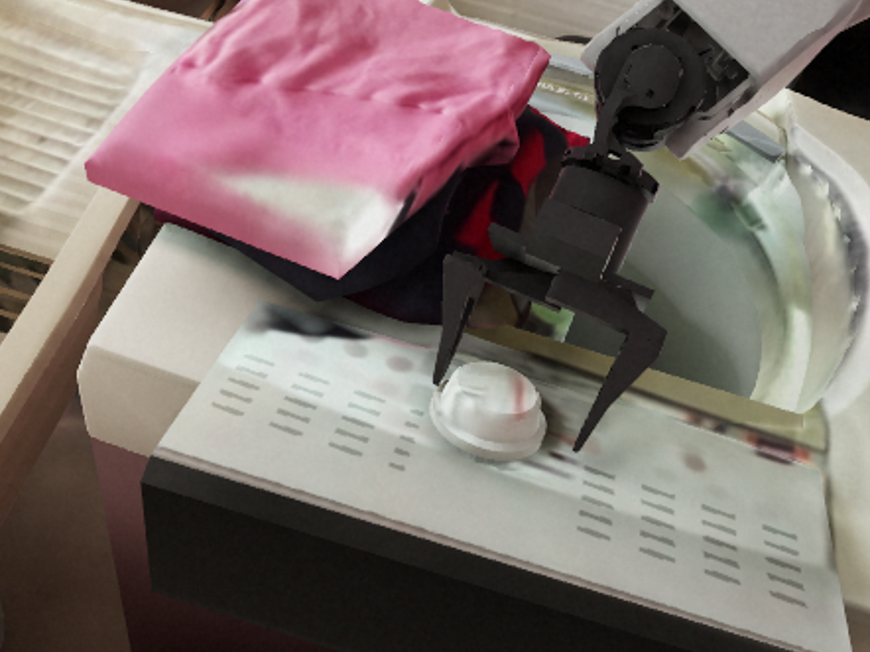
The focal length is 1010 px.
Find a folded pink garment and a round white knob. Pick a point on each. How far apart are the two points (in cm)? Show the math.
Folded pink garment: pixel (248, 154), depth ≈ 62.7 cm
Round white knob: pixel (493, 394), depth ≈ 59.2 cm
Difference in the image plane ≈ 20.7 cm
Depth difference = 62.7 − 59.2 = 3.5 cm
Straight-line distance = √(difference in the image plane² + depth difference²) = √(20.7² + 3.5²) = 21.0 cm
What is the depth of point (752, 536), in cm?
57.8
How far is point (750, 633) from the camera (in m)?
0.517
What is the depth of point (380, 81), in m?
0.684
